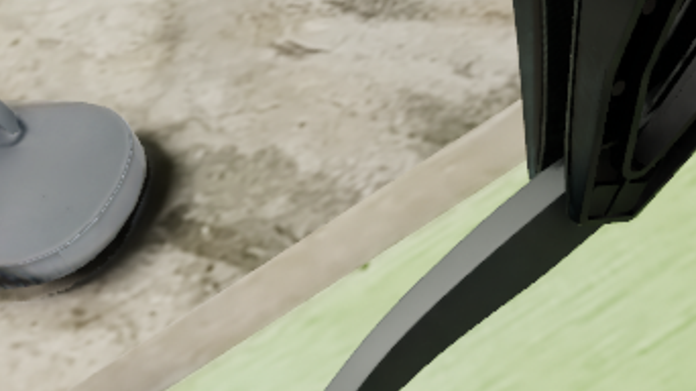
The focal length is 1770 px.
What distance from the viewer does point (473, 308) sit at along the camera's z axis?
296 millimetres

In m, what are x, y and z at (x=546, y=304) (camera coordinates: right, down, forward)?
(0.047, 0.026, 0.420)

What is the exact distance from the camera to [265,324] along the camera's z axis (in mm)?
454

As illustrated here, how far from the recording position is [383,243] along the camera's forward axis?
17.99 inches

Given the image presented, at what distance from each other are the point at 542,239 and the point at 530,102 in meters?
0.023

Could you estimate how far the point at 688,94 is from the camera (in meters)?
0.292

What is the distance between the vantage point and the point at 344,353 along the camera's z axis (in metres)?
0.432

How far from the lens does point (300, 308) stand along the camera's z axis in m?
0.446

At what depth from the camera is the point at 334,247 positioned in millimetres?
462

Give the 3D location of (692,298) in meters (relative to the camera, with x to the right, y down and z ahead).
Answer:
(0.080, 0.024, 0.407)

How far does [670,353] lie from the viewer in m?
0.400

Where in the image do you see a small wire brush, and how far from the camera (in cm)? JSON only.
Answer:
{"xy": [524, 231], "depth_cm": 29.3}

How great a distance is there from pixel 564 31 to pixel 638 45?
0.015 meters
